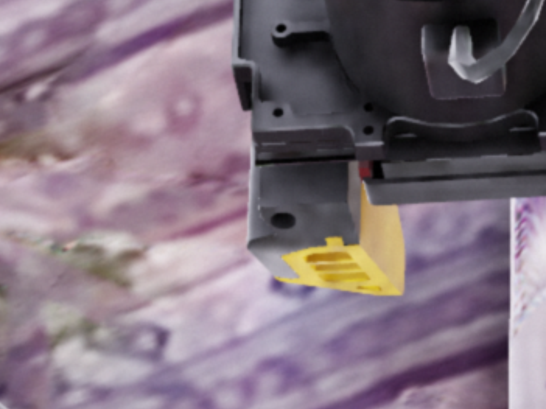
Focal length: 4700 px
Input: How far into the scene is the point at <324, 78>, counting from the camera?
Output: 103.4 cm
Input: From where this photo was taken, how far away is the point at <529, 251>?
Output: 112.8 cm
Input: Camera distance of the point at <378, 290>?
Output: 110.6 cm
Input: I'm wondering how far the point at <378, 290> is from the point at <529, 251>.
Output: 4.4 cm
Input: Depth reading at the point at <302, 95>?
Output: 103.2 cm
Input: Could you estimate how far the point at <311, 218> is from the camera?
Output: 104.7 cm
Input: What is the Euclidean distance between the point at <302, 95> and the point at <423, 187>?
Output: 3.4 cm
